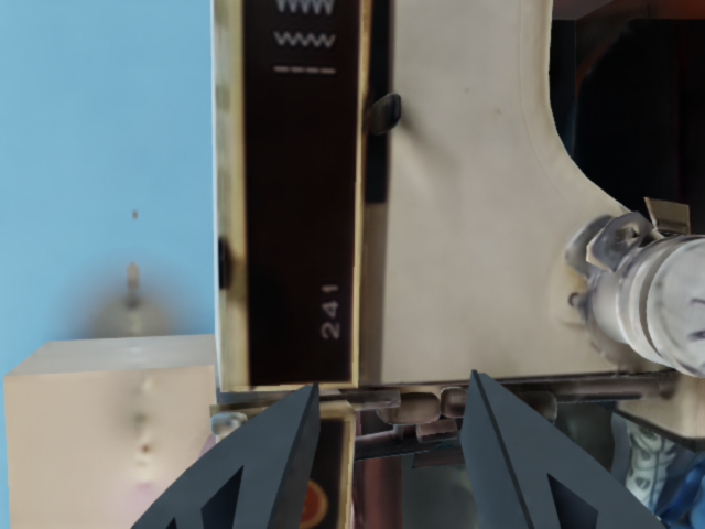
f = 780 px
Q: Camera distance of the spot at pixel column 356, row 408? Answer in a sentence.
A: From where the picture was taken, the spot at pixel column 356, row 408 is about 17.0 centimeters away.
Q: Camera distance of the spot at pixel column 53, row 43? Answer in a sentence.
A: From where the picture was taken, the spot at pixel column 53, row 43 is about 58.1 centimeters away.
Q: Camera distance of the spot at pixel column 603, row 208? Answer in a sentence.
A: From where the picture was taken, the spot at pixel column 603, row 208 is about 17.2 centimeters away.
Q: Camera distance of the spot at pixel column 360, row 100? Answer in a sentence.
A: From where the picture was taken, the spot at pixel column 360, row 100 is about 14.9 centimeters away.
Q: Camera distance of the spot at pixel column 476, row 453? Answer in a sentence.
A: From where the picture was taken, the spot at pixel column 476, row 453 is about 10.4 centimeters away.
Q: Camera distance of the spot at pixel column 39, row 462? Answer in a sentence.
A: From where the picture was taken, the spot at pixel column 39, row 462 is about 44.1 centimeters away.
